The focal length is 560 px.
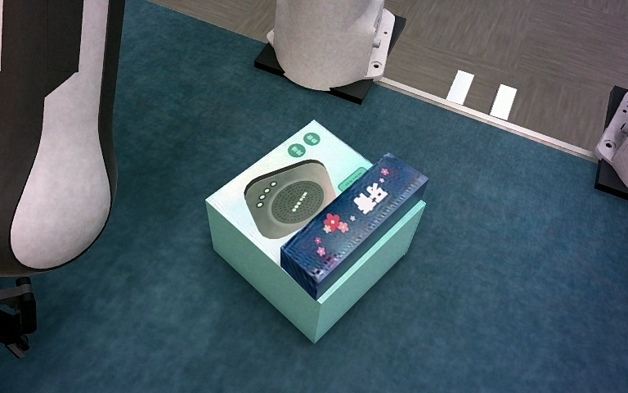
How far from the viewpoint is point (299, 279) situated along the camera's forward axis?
0.506 metres

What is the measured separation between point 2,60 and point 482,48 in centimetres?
198.4

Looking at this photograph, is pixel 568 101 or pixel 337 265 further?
pixel 568 101

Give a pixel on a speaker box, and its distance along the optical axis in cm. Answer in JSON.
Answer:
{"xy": [290, 178], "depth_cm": 58.5}

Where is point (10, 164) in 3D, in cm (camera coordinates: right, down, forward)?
(-15.2, -1.6, 28.0)

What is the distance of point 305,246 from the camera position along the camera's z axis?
499 millimetres

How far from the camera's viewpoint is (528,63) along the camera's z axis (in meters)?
2.003

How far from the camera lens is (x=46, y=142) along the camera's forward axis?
286mm

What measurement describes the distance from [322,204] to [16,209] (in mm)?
324

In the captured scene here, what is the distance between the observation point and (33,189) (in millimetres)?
290

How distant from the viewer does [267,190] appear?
575mm

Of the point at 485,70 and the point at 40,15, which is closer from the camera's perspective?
the point at 40,15

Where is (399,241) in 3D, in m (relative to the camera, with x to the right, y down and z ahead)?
(0.091, 0.048, 0.595)

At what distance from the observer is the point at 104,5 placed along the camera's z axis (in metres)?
0.281

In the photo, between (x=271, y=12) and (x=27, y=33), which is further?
(x=271, y=12)

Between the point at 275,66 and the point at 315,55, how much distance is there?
0.254ft

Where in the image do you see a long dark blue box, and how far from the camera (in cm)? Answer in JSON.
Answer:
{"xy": [356, 205], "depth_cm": 52.7}

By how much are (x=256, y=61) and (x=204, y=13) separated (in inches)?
53.57

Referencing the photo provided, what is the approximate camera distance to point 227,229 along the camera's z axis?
22.37 inches
